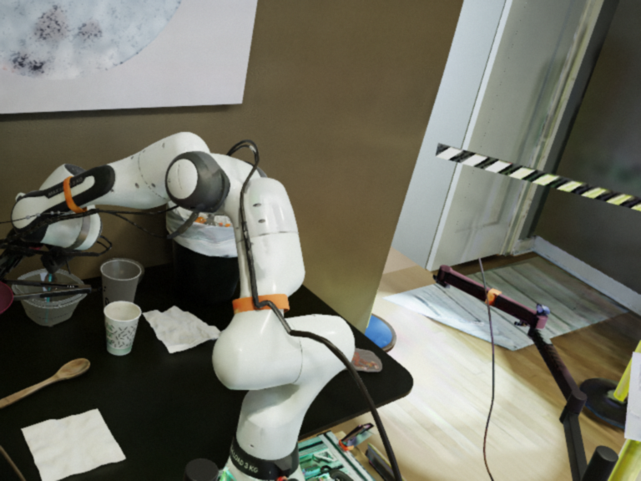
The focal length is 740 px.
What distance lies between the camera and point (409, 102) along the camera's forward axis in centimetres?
263.2

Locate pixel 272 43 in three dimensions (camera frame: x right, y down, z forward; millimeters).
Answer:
(-139, -568, 2132)

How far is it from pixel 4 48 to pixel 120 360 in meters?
0.771

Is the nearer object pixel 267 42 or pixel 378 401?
pixel 378 401

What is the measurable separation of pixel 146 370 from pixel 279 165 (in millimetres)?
852

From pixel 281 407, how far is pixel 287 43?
1.251 metres

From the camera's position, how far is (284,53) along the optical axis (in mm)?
2174

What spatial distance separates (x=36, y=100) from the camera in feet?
5.660

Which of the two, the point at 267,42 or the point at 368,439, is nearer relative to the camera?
the point at 267,42

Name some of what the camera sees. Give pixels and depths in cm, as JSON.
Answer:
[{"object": "patterned paper cup", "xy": [119, 331], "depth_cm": 178.8}, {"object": "tall translucent plastic cup", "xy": [123, 275], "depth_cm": 191.2}, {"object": "crumpled white tissue", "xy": [174, 327], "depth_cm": 197.0}, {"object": "flat white napkin", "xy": [72, 448], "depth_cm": 152.4}, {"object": "wooden spoon", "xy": [65, 370], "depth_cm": 172.7}]

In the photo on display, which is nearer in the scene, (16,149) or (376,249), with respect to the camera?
(16,149)

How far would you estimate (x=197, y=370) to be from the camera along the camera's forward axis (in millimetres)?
1840

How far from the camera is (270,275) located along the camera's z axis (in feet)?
3.986

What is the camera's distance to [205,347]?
192.9cm

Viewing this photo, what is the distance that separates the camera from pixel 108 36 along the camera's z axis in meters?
1.763

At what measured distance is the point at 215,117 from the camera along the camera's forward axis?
2.127 metres

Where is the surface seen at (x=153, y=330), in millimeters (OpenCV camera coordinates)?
(-441, 237, 1952)

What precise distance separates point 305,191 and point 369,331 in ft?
3.566
